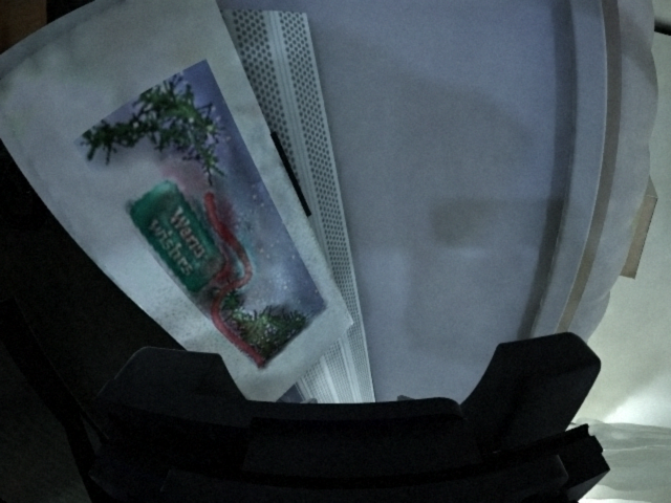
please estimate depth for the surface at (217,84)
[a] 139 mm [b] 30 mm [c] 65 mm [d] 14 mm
a
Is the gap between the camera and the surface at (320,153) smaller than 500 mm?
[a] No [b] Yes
b
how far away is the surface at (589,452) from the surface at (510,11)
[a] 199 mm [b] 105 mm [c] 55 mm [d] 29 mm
a
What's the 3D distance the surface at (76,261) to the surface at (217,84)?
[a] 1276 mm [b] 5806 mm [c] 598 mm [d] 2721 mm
c
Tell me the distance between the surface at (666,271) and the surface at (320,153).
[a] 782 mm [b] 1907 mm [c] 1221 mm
a
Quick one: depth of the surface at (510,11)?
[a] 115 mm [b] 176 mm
a
